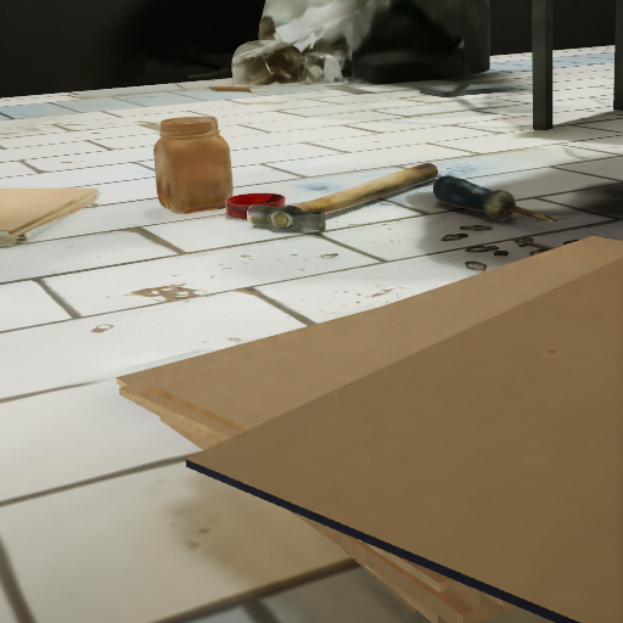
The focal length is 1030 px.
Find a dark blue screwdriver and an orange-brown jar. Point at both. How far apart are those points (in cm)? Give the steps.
Dark blue screwdriver: pixel (472, 196), depth ≈ 102.2 cm
Orange-brown jar: pixel (184, 155), depth ≈ 106.3 cm
Gap across the image ≈ 29.5 cm
Depth gap = 106.3 - 102.2 = 4.1 cm
Total distance = √(gap across the image² + depth gap²) = √(29.5² + 4.1²) = 29.8 cm
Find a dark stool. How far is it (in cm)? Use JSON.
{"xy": [542, 45], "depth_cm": 151.8}
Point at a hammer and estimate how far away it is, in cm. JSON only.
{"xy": [316, 220], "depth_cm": 97.7}
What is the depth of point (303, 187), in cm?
120.2
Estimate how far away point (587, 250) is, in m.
0.603
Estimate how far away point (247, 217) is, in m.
1.018
